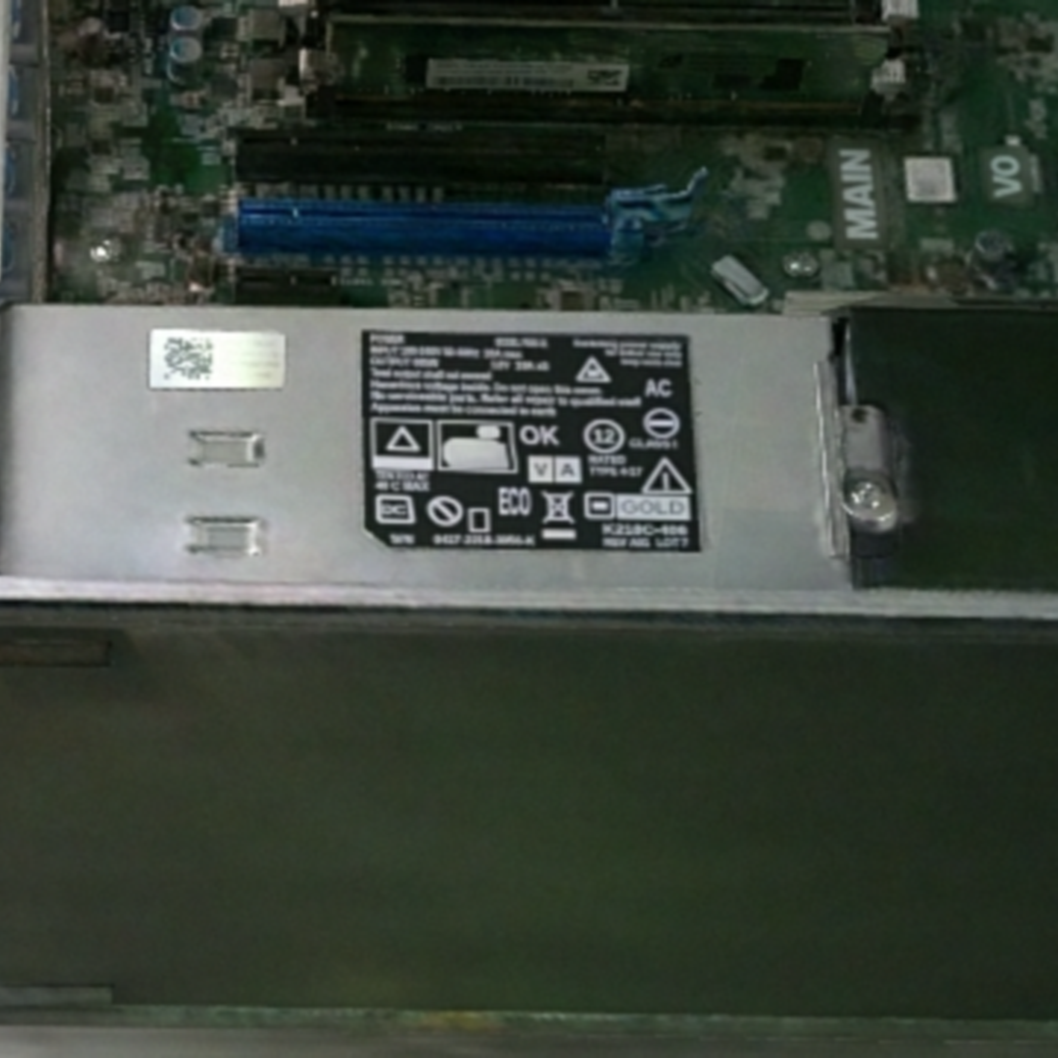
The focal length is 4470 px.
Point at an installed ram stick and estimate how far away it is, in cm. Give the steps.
Pixel: (515, 69)
Endpoints: (332, 57), (872, 68)
Size in the image = sqrt((872 - 332)^2 + (68 - 57)^2) = 540 px
True size: about 12.9 cm
Depth = focal length * true size / size in the image = 4470 * 12.9 / 540 = 106.8 cm
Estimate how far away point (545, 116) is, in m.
1.080
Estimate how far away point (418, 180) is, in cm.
107.2
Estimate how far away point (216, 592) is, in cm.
83.4
